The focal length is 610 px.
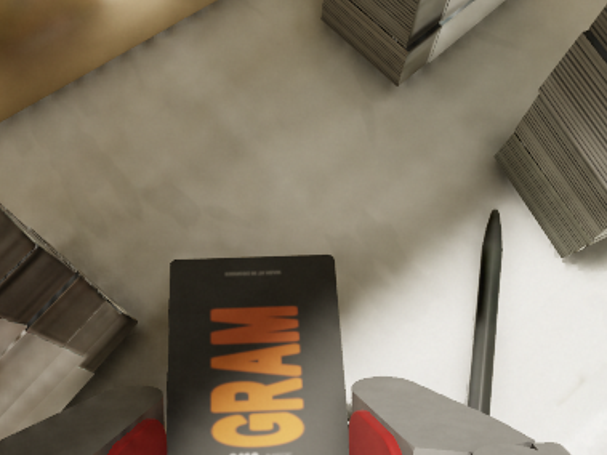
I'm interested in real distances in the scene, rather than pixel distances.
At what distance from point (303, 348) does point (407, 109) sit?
0.14 metres

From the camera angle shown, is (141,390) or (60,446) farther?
(141,390)

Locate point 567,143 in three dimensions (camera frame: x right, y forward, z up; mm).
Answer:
(91, 215, 29)

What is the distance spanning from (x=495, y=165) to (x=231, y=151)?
0.11 meters

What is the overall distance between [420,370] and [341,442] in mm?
72

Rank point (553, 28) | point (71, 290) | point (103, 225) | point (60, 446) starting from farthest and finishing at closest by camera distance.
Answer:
point (553, 28) > point (103, 225) > point (71, 290) > point (60, 446)

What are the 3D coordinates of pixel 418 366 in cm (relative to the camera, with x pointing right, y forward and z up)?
(4.3, 23.5, -5.2)

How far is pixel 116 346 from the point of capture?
23.1 cm

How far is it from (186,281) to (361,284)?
8.5cm

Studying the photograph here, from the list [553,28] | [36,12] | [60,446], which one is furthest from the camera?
[553,28]

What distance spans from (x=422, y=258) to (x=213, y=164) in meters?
0.10

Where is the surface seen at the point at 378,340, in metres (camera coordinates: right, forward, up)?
(0.028, 0.238, -0.043)

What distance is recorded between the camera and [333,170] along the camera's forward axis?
26.1 cm

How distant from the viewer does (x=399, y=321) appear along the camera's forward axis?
0.24m

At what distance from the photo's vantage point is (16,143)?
25.9 cm

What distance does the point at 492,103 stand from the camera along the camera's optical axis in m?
0.28

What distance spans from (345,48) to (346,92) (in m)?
0.02

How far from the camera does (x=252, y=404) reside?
172 mm

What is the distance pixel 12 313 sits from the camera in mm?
147

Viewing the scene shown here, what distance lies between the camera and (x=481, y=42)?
0.29m

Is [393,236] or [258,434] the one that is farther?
[393,236]

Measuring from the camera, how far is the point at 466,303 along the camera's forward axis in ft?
0.80

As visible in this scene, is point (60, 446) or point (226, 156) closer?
point (60, 446)
